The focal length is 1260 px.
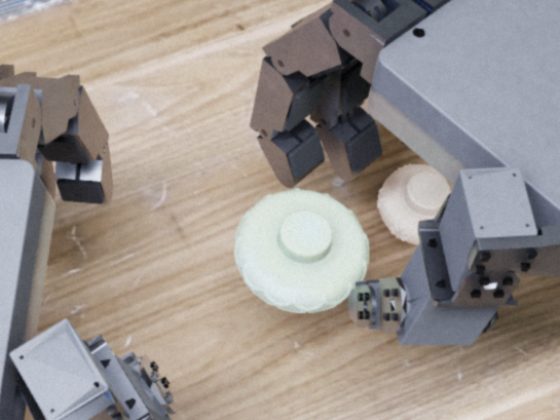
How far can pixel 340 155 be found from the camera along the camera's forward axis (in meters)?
0.650

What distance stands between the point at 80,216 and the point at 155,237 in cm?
4.6

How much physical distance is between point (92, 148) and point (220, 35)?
260mm

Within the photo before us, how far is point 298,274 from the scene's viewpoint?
609 mm

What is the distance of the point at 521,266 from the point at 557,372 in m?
0.276

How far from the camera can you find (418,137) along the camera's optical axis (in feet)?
1.719

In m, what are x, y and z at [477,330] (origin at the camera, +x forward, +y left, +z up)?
(0.526, -0.081, -0.050)

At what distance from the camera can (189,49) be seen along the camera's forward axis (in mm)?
802

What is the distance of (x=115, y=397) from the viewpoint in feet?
1.364

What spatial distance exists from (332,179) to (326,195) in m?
0.133

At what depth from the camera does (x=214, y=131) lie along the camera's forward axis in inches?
30.49

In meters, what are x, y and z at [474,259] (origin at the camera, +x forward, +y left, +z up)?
(0.460, -0.070, -0.018)

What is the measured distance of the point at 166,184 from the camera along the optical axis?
29.61 inches

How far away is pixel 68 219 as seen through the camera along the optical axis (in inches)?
28.83

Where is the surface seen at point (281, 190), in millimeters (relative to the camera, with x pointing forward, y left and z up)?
(760, -1, 12)

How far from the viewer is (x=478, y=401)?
709 millimetres

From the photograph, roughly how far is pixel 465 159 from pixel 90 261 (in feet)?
0.932
